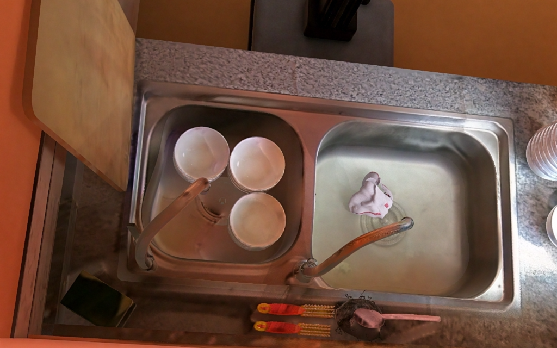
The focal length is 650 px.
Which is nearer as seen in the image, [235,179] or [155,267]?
[155,267]

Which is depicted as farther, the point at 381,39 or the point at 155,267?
the point at 381,39

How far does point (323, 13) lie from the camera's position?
197.6 cm

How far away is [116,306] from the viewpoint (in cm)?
113.8

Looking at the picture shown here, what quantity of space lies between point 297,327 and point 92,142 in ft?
1.701

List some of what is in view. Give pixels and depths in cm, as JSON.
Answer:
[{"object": "wooden cutting board", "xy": [80, 84], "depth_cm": 97.6}, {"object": "steel double sink", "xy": [313, 126], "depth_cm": 138.2}, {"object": "steel tap", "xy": [305, 271], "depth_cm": 118.4}, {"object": "pink spoon", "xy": [374, 320], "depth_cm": 121.9}]

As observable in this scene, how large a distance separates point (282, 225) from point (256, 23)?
0.941m

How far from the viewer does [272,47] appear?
2.076m

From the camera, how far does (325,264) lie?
42.08 inches

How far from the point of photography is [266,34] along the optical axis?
2083 millimetres

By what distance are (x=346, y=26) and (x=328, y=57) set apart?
0.126 metres

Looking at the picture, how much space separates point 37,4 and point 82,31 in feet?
0.555

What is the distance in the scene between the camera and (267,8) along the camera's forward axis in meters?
2.105

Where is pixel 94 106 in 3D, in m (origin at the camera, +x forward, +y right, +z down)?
(1.046, -0.295, -0.108)

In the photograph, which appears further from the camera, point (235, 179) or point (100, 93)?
point (235, 179)

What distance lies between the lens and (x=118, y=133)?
119.6 centimetres

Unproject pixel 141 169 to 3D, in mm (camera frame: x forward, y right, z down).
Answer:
(1303, -273, -9)

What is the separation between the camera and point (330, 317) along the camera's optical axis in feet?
4.105
